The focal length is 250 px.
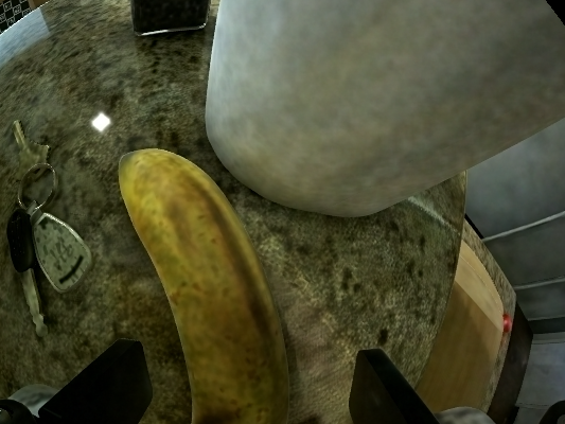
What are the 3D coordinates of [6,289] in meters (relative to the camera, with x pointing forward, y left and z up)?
(0.059, 0.128, -0.034)

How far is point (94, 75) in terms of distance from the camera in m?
0.106

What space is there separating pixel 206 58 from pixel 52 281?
15.2 centimetres

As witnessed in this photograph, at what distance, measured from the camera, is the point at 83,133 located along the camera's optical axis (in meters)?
0.095

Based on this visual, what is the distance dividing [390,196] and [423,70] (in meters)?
0.067

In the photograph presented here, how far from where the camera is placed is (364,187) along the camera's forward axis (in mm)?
90

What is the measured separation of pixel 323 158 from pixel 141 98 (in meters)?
0.108

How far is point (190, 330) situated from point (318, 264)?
6.9 cm

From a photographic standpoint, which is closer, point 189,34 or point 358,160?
point 358,160

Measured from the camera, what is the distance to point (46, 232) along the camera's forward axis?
0.073m

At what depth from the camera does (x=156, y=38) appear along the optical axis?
0.130 meters

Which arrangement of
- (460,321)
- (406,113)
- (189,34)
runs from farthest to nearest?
(460,321) → (189,34) → (406,113)

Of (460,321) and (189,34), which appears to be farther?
(460,321)

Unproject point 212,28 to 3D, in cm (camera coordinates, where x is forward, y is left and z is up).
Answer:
(14.9, 5.0, 14.2)

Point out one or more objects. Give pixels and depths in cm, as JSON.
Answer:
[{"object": "keys", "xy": [59, 253], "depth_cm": 7.4}, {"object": "banana", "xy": [245, 368], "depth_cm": 5.8}]

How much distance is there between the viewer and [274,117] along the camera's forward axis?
68 millimetres

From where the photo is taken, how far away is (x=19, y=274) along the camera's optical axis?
6.4 cm

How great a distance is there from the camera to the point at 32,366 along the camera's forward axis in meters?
0.053
